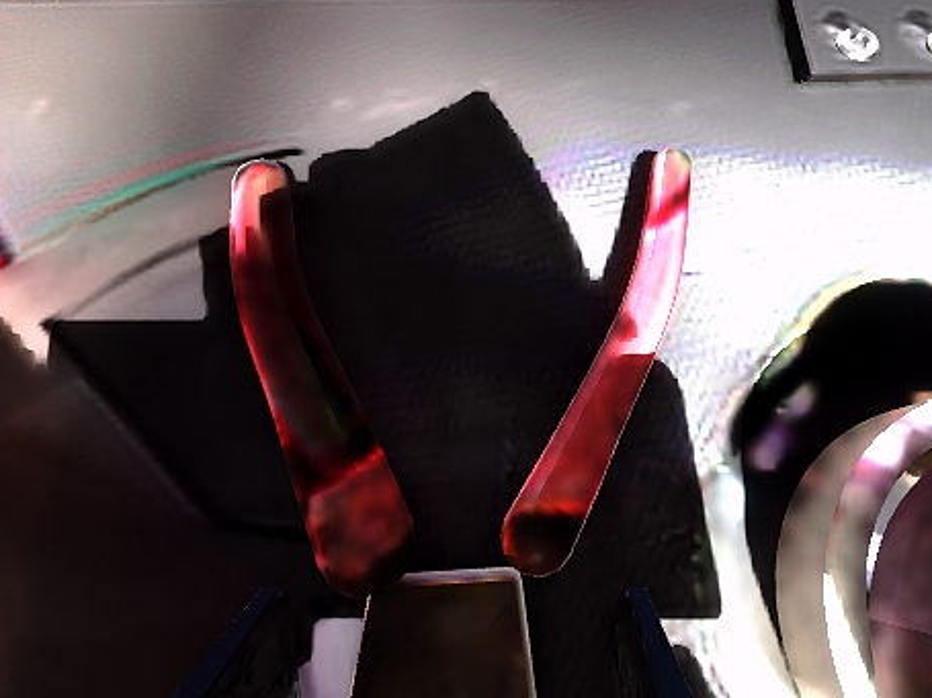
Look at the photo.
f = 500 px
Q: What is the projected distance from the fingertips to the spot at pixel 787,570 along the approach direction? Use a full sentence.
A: The fingertips would come level with the spot at pixel 787,570 after a forward move of 1.2 centimetres.
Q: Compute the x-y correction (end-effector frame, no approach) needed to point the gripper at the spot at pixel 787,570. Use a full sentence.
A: The horizontal and vertical correction to target the spot at pixel 787,570 is 7.2 centimetres to the right and 0.9 centimetres up.
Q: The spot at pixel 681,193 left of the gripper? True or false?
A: false
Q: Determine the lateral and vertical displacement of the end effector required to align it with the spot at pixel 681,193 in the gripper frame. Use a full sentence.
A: To line the gripper up with the spot at pixel 681,193 in its own frame, it should move 5.4 centimetres to the right and 9.2 centimetres up.
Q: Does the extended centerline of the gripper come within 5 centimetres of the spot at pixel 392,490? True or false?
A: true
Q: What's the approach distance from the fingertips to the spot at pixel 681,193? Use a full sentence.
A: Counting only the direction the gripper points, the spot at pixel 681,193 is ahead of the jaw tips by 4.9 centimetres.
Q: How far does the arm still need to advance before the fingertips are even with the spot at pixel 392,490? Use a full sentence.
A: The gripper's remaining advance to be level with the spot at pixel 392,490 is 1.1 centimetres.
